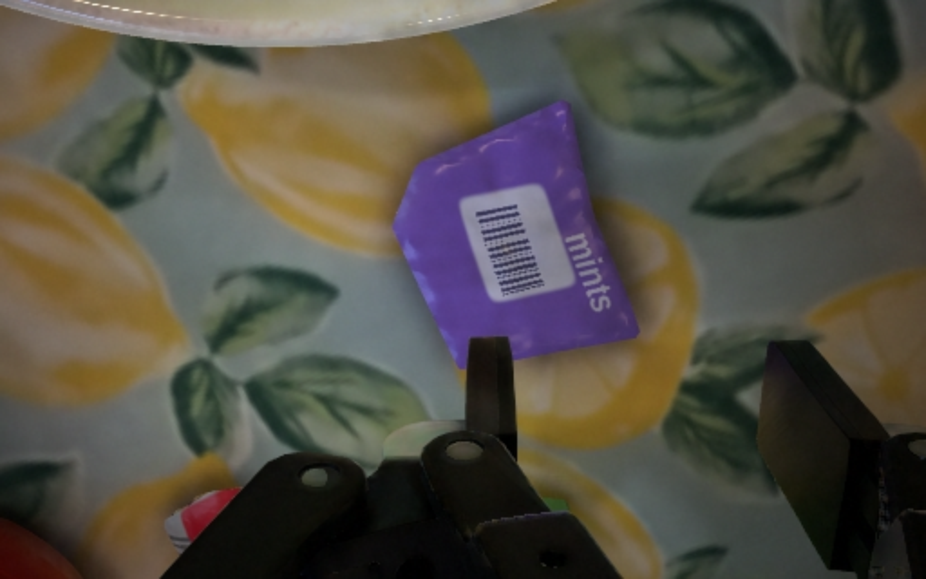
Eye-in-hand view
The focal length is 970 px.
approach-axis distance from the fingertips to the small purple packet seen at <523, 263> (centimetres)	9.0
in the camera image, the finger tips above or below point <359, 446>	above
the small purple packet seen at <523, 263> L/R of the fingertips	left
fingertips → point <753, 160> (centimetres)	11.2
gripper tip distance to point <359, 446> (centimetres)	13.1
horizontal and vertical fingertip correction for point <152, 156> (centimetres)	left 11.2, then up 2.0
